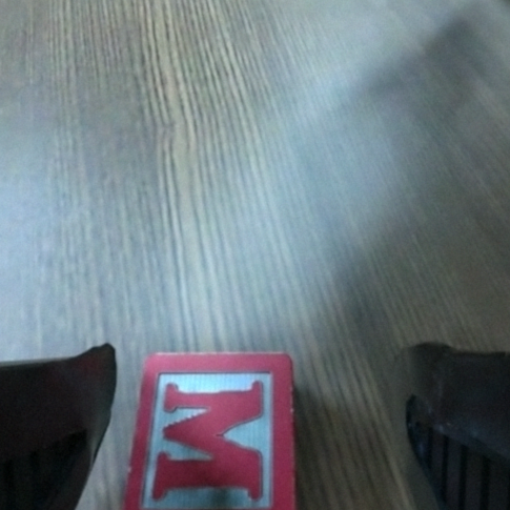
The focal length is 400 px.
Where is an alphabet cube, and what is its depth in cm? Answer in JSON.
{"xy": [190, 461], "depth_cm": 7.2}
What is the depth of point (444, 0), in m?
0.192
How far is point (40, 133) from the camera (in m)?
0.149
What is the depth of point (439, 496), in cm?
5.7
